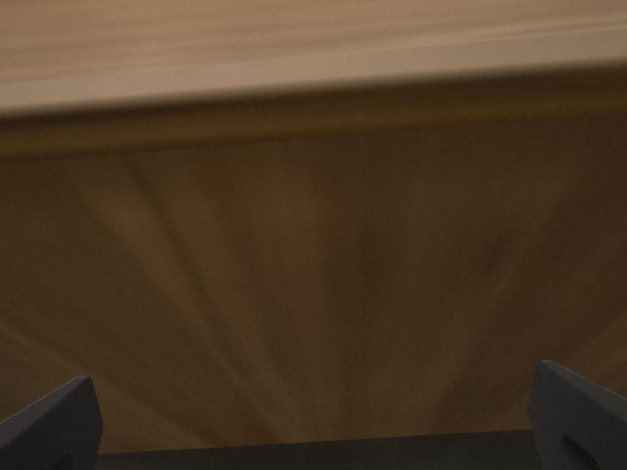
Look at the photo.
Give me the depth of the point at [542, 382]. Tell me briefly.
The depth is 11.1 cm.
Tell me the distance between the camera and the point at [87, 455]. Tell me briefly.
About 10.9 cm.
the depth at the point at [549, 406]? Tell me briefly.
Looks like 10.8 cm.
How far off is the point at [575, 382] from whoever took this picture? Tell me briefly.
Close to 9.9 cm.
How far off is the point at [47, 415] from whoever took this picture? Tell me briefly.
Around 9.3 cm.
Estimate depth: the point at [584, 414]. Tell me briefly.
Close to 9.4 cm.
